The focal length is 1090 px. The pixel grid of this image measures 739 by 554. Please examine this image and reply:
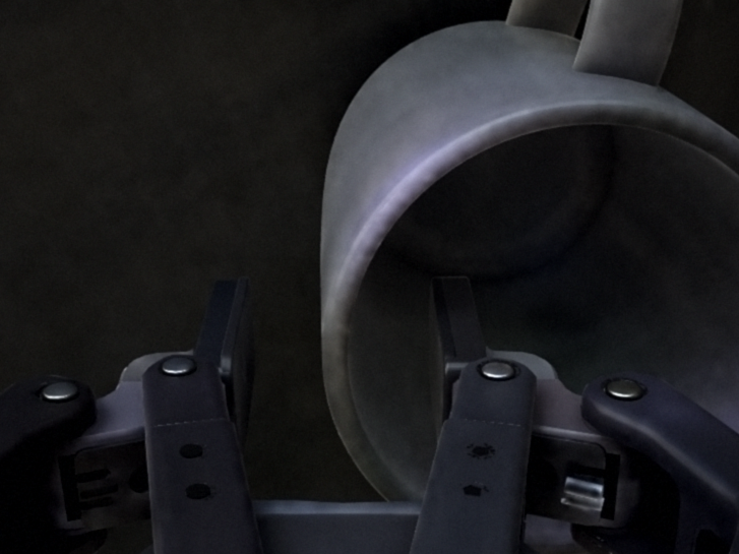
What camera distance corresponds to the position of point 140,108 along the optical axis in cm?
27.6

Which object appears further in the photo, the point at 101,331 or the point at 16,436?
the point at 101,331

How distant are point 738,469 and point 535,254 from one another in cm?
15.0

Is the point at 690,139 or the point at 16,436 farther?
the point at 690,139

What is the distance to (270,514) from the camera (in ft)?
0.46

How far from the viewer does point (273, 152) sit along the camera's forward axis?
28.4 centimetres

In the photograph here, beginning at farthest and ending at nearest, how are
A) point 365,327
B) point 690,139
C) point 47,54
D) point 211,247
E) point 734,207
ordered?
point 211,247
point 47,54
point 365,327
point 734,207
point 690,139

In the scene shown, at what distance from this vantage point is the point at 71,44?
269 mm

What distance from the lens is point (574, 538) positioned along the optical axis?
171 millimetres

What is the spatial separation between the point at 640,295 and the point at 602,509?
10.1cm

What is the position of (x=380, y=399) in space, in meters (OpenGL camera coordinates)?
(0.002, -0.025, -0.220)

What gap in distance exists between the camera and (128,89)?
10.80 inches

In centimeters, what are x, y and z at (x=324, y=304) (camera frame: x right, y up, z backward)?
(-0.8, -0.5, -19.1)

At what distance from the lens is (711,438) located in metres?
0.15

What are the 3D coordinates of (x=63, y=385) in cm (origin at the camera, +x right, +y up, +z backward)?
(-4.6, -1.6, -16.1)

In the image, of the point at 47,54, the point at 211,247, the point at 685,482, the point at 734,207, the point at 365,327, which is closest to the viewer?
the point at 685,482

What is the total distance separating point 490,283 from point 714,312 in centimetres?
7.3

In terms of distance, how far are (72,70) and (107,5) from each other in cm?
1.9

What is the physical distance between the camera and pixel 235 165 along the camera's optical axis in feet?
0.93

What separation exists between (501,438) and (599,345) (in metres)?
0.12

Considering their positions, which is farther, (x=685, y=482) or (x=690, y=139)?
(x=690, y=139)

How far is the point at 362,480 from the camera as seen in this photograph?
12.90 inches

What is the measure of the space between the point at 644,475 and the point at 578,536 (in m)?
0.01
